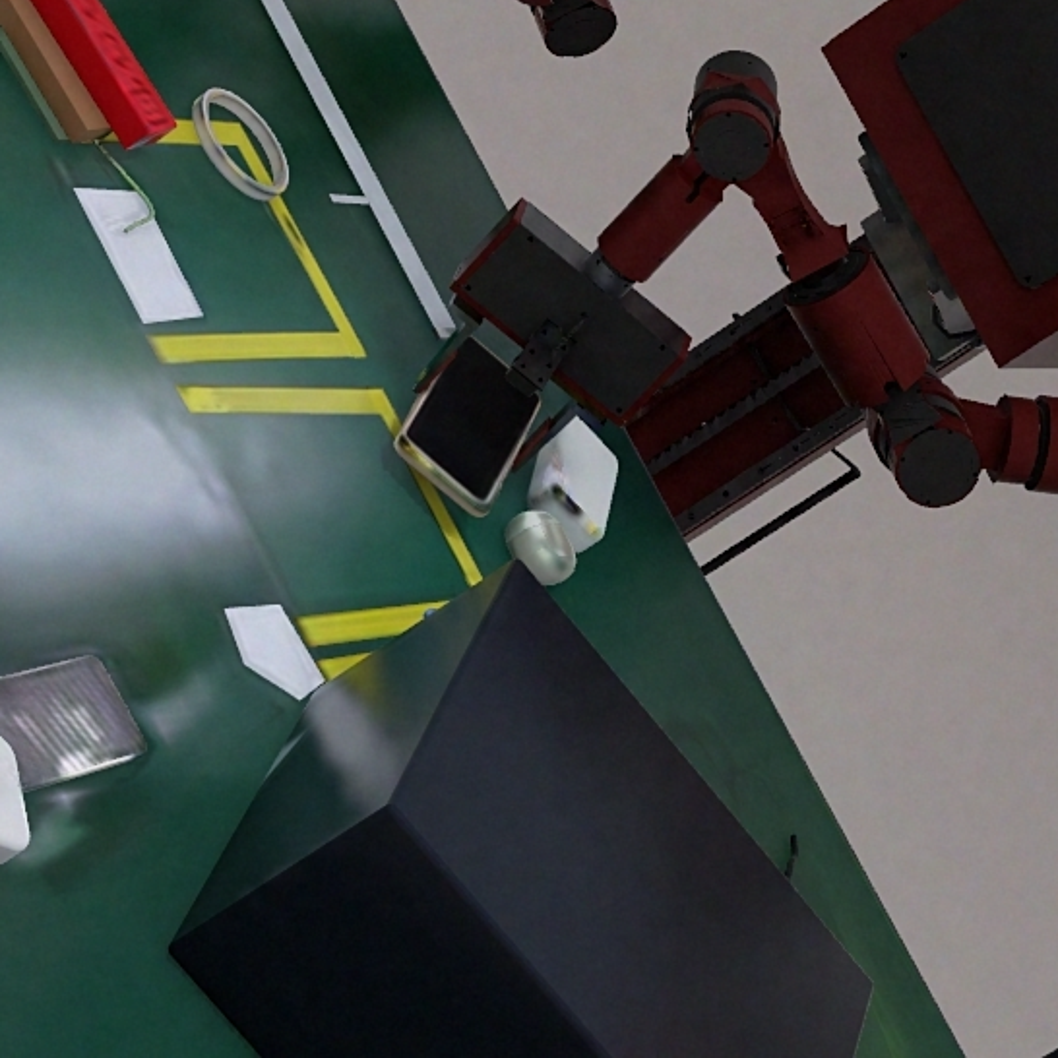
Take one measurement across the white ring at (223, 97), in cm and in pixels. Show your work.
True size ≈ 9.0 cm
Edges: (203, 94), (278, 195)
Apparent size = √((278 − 203)² + (195 − 94)²) = 126 px
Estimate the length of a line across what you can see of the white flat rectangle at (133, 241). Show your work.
True size ≈ 10.3 cm
Edges: (106, 190), (174, 319)
Apparent size = √((174 − 106)² + (319 − 190)²) = 146 px
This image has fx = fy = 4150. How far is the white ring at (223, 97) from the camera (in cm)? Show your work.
Distance from the camera = focal length × true size ÷ apparent size = 4150 × 9.0 ÷ 126 = 296.4 cm
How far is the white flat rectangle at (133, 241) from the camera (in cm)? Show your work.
Distance from the camera = focal length × true size ÷ apparent size = 4150 × 10.3 ÷ 146 = 292.8 cm
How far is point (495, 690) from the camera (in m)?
2.51
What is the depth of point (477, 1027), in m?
2.40
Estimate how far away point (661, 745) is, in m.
2.65
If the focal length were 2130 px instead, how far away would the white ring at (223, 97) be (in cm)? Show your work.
Distance from the camera = focal length × true size ÷ apparent size = 2130 × 9.0 ÷ 126 = 152.1 cm
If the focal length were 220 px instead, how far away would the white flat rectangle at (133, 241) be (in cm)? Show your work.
Distance from the camera = focal length × true size ÷ apparent size = 220 × 10.3 ÷ 146 = 15.5 cm
